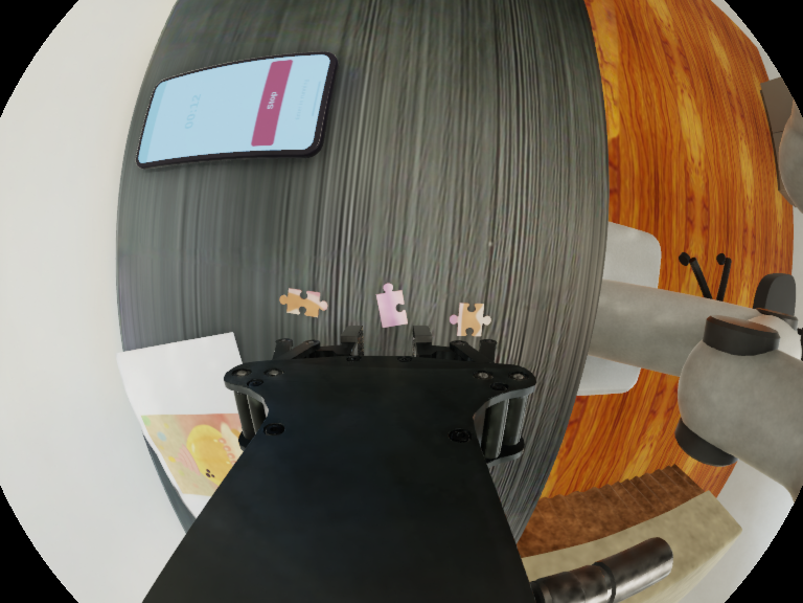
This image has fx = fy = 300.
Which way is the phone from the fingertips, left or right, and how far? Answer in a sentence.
Measured left/right from the fingertips, the phone sits 119 mm to the left.
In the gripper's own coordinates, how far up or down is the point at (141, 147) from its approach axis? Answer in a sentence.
The up/down offset of the point at (141, 147) from the tool axis, in the gripper's own frame, is 138 mm up.
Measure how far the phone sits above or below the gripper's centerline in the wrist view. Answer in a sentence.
In the gripper's frame, the phone's up/down displacement from the approach line is 145 mm up.
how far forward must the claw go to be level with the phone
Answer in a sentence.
Only counting the approach direction, the phone is forward of the fingertip plane by 30 mm.
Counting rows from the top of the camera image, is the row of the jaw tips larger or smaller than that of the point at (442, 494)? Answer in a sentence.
The row number is smaller for the jaw tips.
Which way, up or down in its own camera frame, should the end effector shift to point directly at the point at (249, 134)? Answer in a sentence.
Aiming the end effector at the point at (249, 134) requires, in the camera image, a move up.
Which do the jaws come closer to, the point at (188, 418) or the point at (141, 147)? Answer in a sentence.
The fingertips lie closer to one of the point at (188, 418) and the point at (141, 147): the point at (188, 418).
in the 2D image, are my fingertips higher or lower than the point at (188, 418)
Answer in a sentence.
The fingertips are higher in the 2D image.
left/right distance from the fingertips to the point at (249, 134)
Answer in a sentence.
Seen from the wrist camera, the point at (249, 134) is offset from the fingertips by 90 mm to the left.
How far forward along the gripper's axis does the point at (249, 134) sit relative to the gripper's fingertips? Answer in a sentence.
The approach depth from the fingertips to the point at (249, 134) is about 30 mm.
